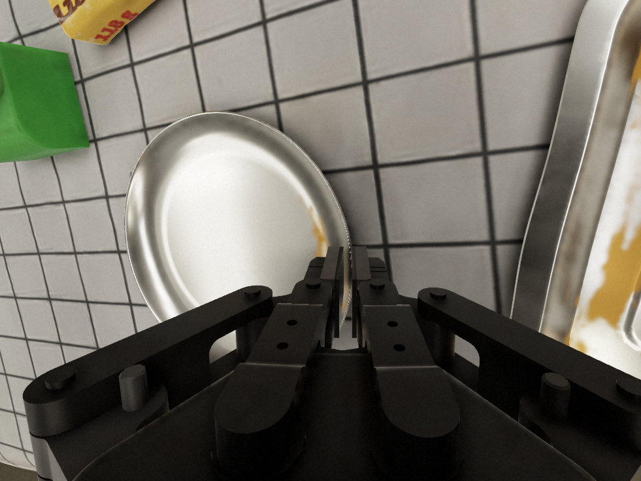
How far must the end effector move forward until its tips are level with the green toy block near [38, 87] (cm)? Reply in plain English.
=> The green toy block is 7.1 cm ahead.
Do we move right or left to line up with the green toy block? Reply in plain English.
=> I'd say left.
